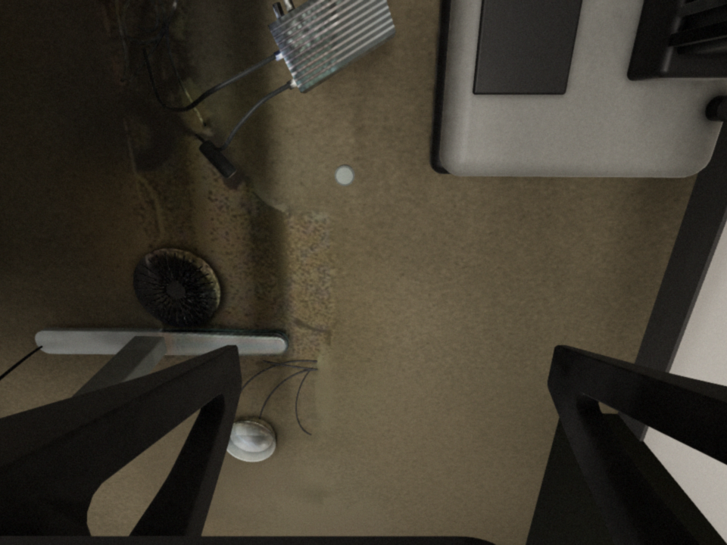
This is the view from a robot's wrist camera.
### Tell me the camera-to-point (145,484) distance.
Approximately 129.2 cm

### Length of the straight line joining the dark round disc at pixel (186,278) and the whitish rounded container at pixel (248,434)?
Approximately 52.3 cm

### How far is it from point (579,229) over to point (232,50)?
Approximately 86.1 cm

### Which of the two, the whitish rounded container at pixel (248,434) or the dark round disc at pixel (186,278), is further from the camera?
The whitish rounded container

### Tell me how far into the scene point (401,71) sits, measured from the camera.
Approximately 82.2 cm

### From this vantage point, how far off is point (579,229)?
Approximately 94.2 cm

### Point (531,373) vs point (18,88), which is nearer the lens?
Point (18,88)

